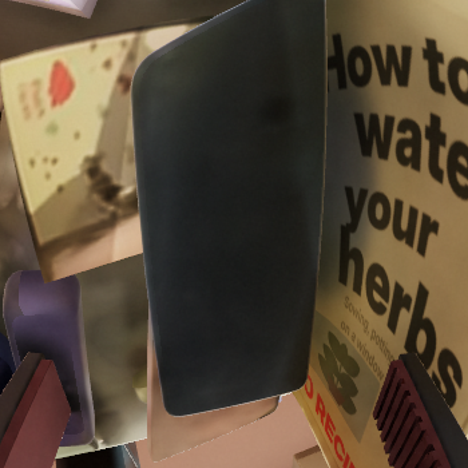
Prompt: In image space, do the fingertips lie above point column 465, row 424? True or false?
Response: True.

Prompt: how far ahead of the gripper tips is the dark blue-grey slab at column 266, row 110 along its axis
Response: 3.1 cm in the pointing direction.

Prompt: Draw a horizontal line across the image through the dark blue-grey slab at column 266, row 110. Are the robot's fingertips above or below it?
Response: In the image, the robot's fingertips are below the dark blue-grey slab at column 266, row 110.

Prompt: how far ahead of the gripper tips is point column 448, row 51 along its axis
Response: 1.3 cm in the pointing direction.

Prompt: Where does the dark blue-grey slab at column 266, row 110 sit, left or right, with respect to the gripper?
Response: Right, I think.

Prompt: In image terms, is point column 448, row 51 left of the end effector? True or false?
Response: false

